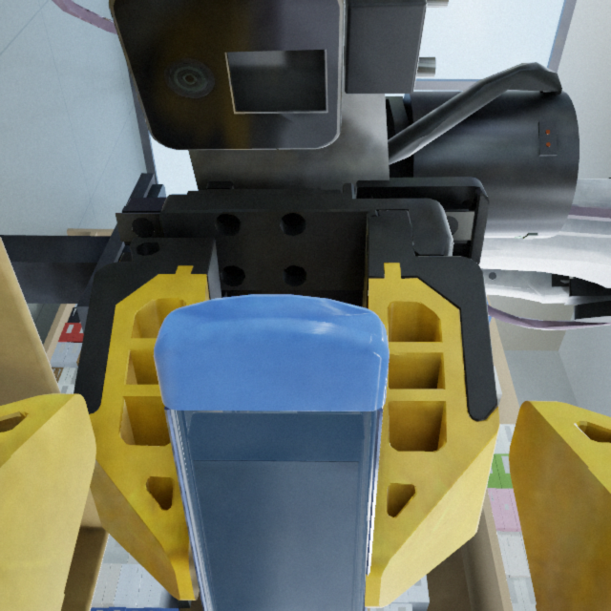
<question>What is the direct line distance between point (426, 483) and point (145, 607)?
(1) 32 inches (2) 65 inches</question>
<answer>2</answer>
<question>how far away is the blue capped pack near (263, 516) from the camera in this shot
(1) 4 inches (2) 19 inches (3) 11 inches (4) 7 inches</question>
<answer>1</answer>
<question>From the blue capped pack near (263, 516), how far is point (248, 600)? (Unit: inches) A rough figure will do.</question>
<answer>1 inch</answer>
